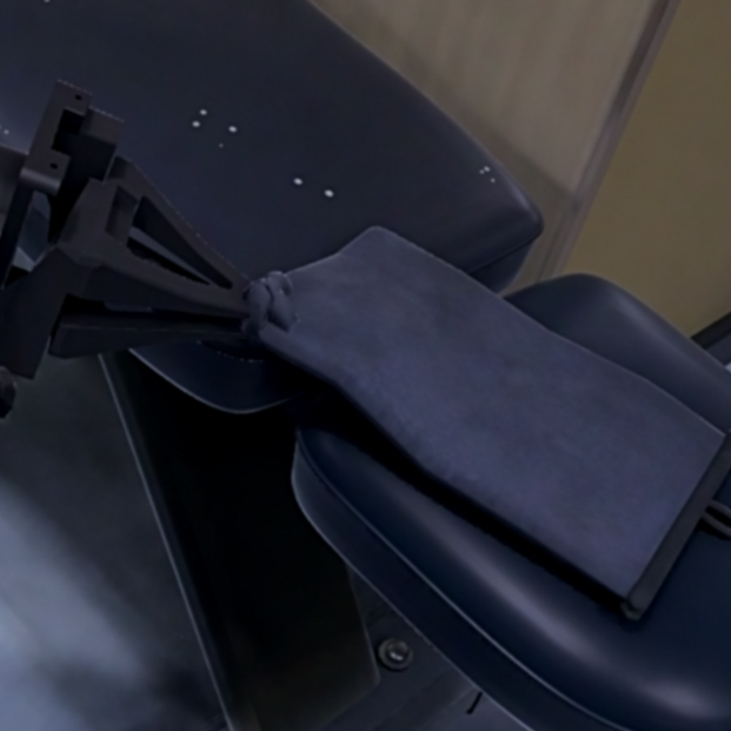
Query: What distance separates pixel [477, 392] from the camera?
(A) 21.2cm
(B) 13.9cm
(C) 49.3cm
(D) 32.3cm
Result: C
Query: Tell me the distance from the camera to the dark grey cloth at [565, 422].
(A) 49.3cm
(B) 31.6cm
Result: A
Query: In this photo, does pixel [400, 24] lie less than 100cm from the point the shot was taken from?
(A) No
(B) Yes
Result: B
